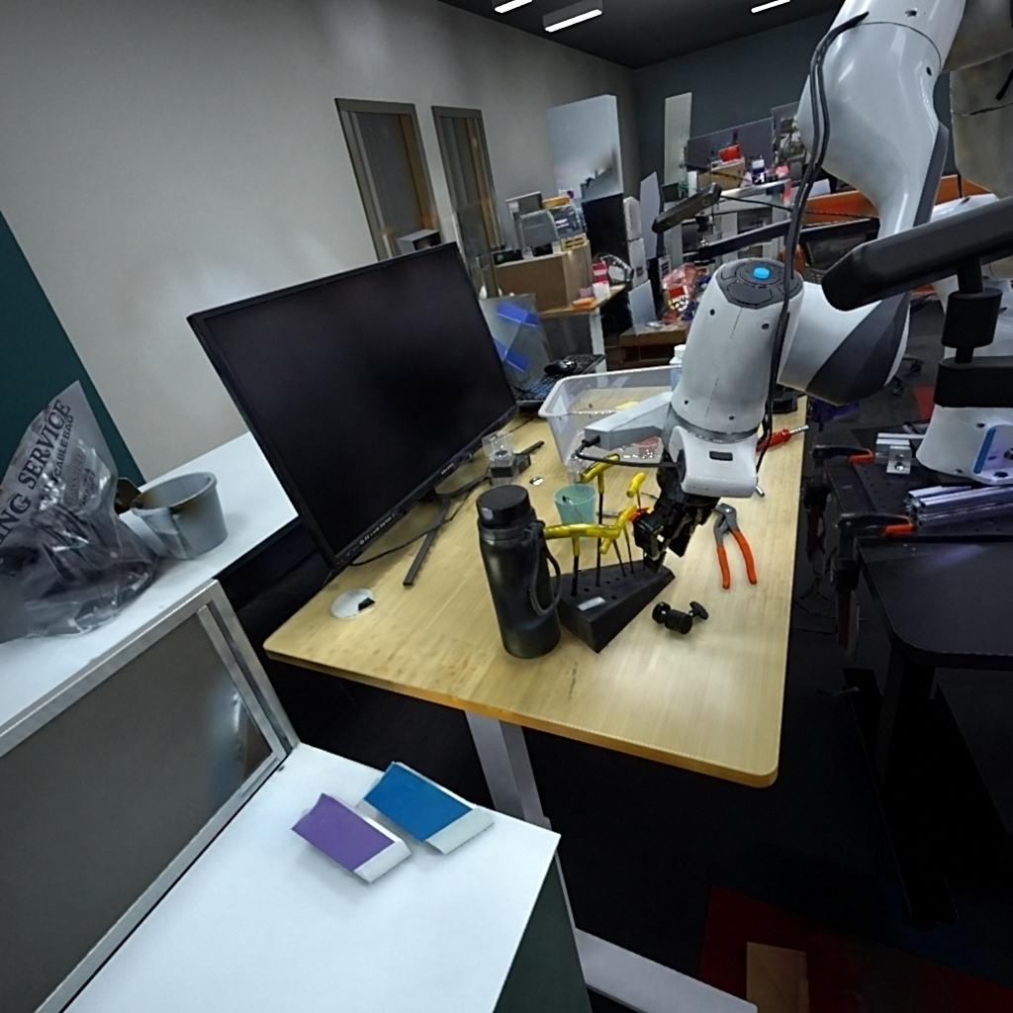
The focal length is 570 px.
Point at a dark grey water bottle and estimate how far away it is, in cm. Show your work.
Position in the image: (516, 555)
Opposite edges: (490, 592), (560, 575)
Size in the image = sqrt((560 - 490)**2 + (592 - 575)**2) = 72 px
Real size ~ 9.4 cm
Depth = focal length * real size / size in the image = 570 * 9.4 / 72 = 74.4 cm
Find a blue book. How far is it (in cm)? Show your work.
Position in the image: (403, 789)
Opposite edges: (378, 783), (472, 837)
Size in the image = sqrt((472 - 378)**2 + (837 - 783)**2) = 108 px
Real size ~ 13.8 cm
Depth = focal length * real size / size in the image = 570 * 13.8 / 108 = 72.8 cm
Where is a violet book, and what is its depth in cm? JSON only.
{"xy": [334, 822], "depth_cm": 68.2}
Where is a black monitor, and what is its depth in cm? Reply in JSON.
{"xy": [355, 416], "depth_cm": 99.9}
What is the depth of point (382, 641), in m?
0.861
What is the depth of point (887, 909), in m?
1.107
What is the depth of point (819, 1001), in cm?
100.6
